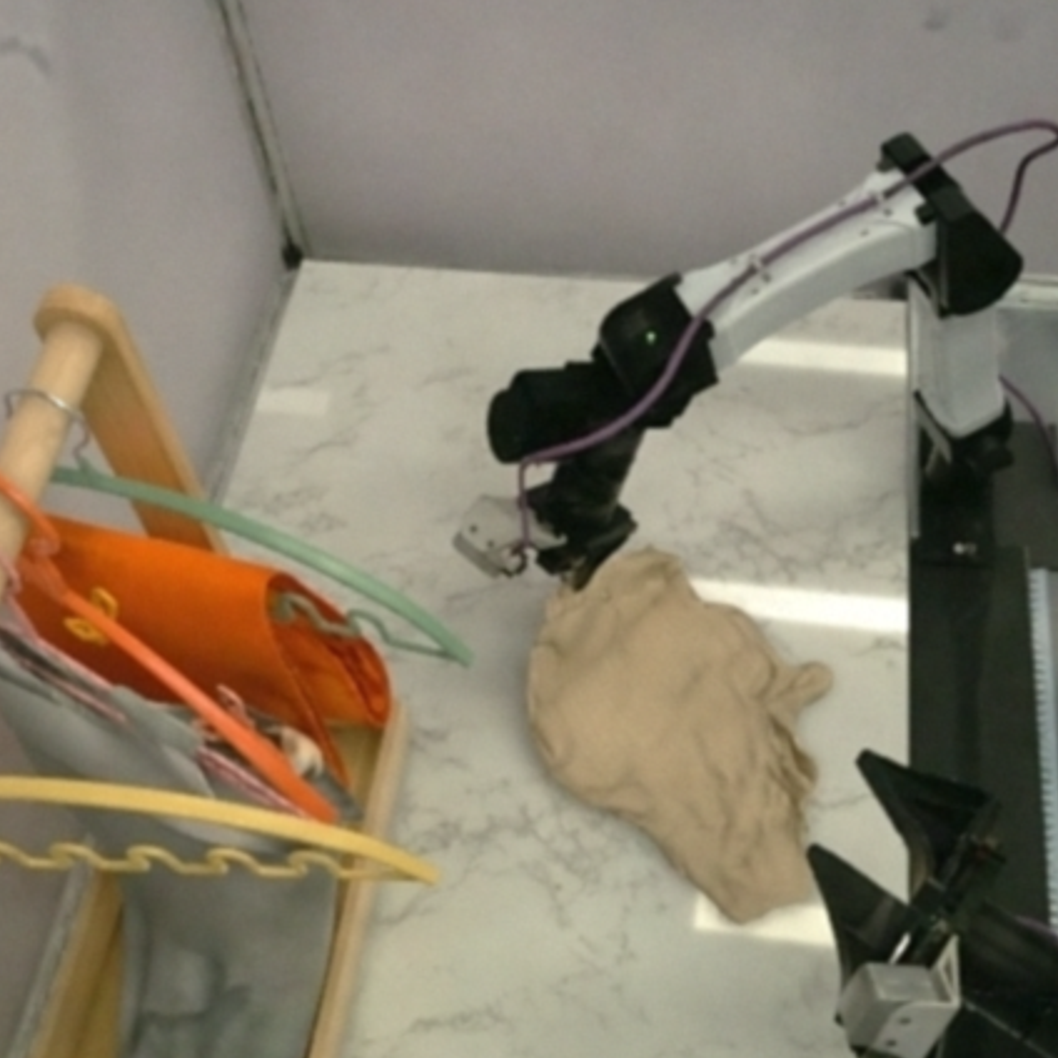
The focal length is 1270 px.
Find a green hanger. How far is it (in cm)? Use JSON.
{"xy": [145, 492], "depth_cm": 72.0}
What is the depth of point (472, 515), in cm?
97.9
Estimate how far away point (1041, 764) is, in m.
1.13
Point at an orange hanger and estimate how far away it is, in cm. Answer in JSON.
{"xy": [293, 789], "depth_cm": 74.7}
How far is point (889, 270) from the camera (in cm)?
92.4
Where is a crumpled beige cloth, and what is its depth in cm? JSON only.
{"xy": [684, 677], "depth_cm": 119.3}
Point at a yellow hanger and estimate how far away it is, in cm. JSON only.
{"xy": [73, 794], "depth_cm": 62.8}
